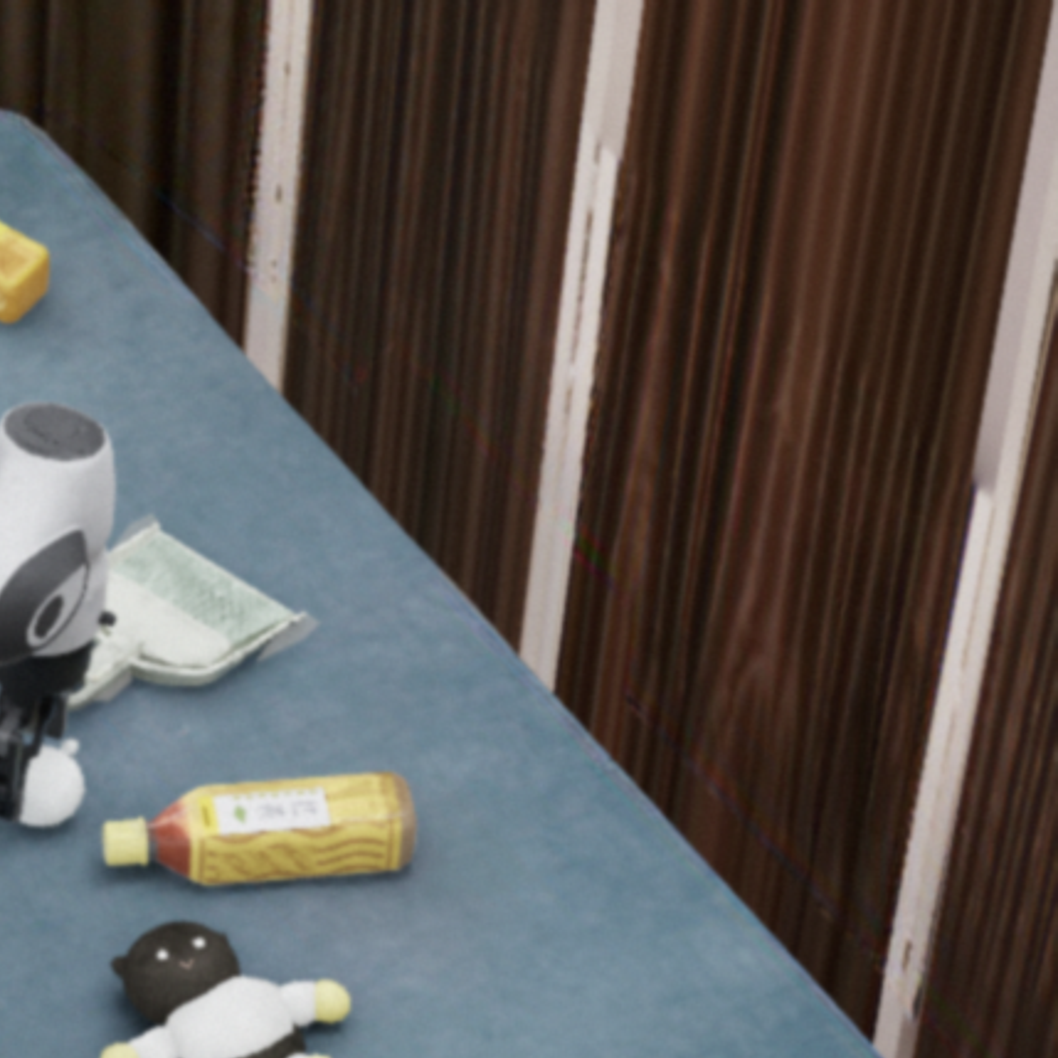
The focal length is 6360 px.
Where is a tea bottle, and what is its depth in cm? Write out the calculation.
Pixel: (257, 827)
Edges: (148, 840), (416, 818)
Apparent size = sqrt((416 - 148)^2 + (840 - 818)^2) = 269 px
True size: about 18.8 cm
Depth = focal length * true size / apparent size = 6360 * 18.8 / 269 = 444.5 cm
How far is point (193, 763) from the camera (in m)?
4.555
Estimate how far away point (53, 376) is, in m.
4.823
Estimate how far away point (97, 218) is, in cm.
494.7
